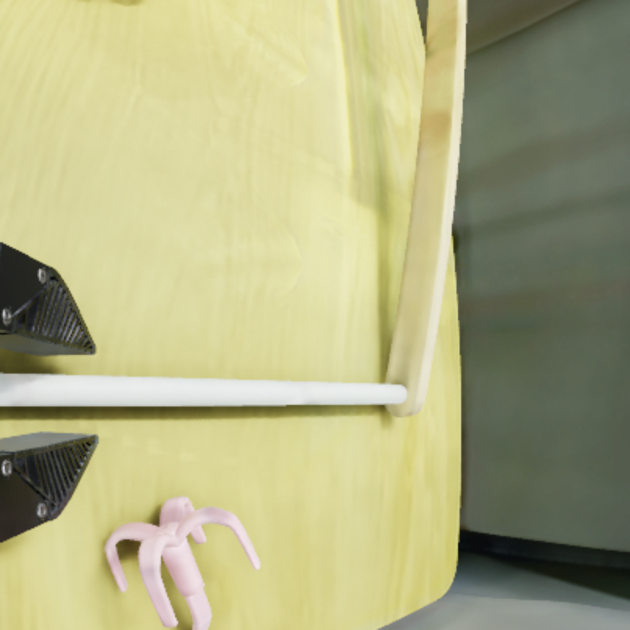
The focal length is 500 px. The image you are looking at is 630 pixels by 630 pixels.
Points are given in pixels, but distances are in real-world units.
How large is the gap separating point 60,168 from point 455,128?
0.246 m

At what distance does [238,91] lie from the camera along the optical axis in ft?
0.950

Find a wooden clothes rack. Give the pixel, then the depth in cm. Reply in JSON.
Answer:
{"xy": [440, 171], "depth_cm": 32.3}

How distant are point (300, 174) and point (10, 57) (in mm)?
187

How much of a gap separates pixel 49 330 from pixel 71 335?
1.7 cm

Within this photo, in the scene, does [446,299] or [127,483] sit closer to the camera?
[127,483]

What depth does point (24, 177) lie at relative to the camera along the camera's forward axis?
0.639 feet

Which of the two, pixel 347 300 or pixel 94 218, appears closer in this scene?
pixel 94 218

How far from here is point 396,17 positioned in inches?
17.58

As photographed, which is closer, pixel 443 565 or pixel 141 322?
pixel 141 322

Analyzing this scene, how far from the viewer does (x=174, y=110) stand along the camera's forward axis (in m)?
0.256

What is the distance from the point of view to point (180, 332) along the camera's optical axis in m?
0.241

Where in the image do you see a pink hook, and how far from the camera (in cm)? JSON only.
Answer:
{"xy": [186, 568], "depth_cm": 18.9}

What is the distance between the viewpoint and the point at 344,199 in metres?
0.343

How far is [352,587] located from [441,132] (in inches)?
12.31

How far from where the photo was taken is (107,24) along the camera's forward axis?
23.1 cm

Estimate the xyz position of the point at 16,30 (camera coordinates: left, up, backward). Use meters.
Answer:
(0.142, 0.150, -0.195)

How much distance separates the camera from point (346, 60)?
1.223 feet

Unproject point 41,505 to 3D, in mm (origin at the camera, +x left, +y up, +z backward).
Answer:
(82, -56, -128)
